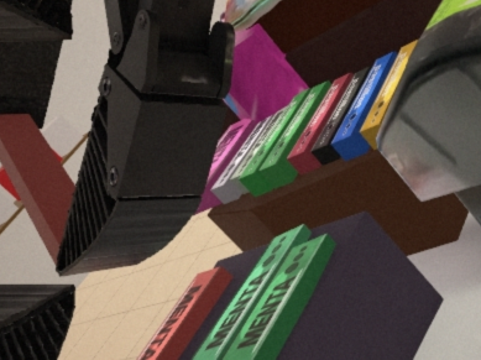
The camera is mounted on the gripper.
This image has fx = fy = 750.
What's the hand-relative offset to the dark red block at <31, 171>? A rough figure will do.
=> left: 4 cm, then down: 0 cm, then forward: 7 cm
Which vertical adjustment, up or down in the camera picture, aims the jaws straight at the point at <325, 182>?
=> down
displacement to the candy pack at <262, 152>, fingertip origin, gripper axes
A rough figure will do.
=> right: 1 cm, then up: 0 cm, then forward: 28 cm
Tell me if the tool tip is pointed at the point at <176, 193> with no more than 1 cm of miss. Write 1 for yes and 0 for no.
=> 0
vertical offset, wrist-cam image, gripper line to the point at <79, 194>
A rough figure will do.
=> down: 1 cm
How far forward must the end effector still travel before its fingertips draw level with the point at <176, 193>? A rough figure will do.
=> 2 cm
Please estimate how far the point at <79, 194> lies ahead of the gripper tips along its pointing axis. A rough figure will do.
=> 3 cm
